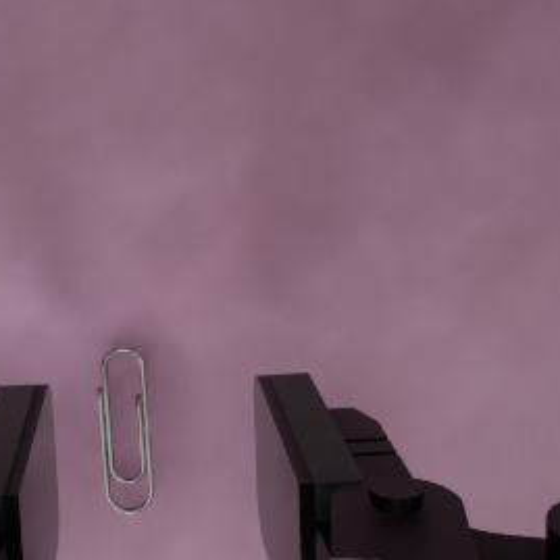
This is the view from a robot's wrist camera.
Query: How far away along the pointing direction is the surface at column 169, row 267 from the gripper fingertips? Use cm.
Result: About 3.7cm.
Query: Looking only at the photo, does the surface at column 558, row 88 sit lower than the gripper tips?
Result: No.
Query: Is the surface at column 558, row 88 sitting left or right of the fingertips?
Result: I'm going with right.
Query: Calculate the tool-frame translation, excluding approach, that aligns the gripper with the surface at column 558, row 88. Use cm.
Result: Move the gripper 6.1cm right and 4.5cm up.
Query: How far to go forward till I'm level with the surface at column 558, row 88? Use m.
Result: Approx. 0.037m.
